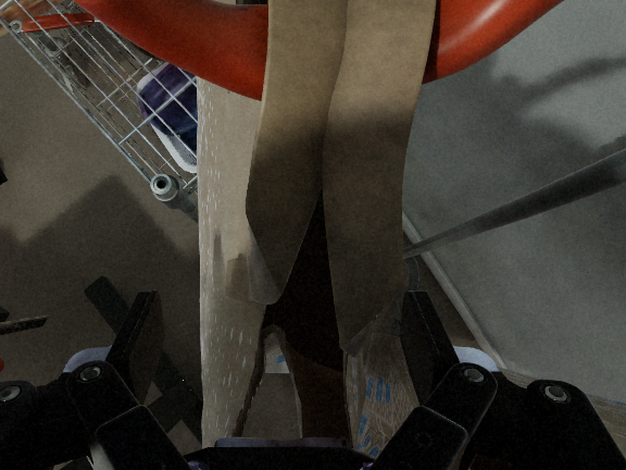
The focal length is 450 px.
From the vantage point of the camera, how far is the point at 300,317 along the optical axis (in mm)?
502

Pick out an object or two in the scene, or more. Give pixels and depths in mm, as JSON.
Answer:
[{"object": "wire rack", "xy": [173, 189], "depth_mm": 519}]

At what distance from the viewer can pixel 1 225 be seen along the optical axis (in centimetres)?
149.3

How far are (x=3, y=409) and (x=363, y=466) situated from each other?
85mm

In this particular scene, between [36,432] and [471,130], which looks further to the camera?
[471,130]

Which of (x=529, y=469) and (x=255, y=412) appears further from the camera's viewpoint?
(x=255, y=412)

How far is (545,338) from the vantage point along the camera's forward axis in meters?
1.081

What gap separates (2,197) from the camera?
1.507 m

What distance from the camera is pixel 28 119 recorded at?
1.548 metres

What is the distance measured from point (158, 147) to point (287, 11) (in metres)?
1.574

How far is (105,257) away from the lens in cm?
149.4

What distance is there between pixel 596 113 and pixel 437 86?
0.334 m

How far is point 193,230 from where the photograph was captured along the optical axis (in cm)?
152.0

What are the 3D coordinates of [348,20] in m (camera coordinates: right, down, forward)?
(0.008, -0.048, 0.102)

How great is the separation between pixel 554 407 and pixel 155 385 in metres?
1.443

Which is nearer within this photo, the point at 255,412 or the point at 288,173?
the point at 288,173

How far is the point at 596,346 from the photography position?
0.903 metres

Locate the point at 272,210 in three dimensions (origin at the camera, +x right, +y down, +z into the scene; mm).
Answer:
(-10, -6, 107)
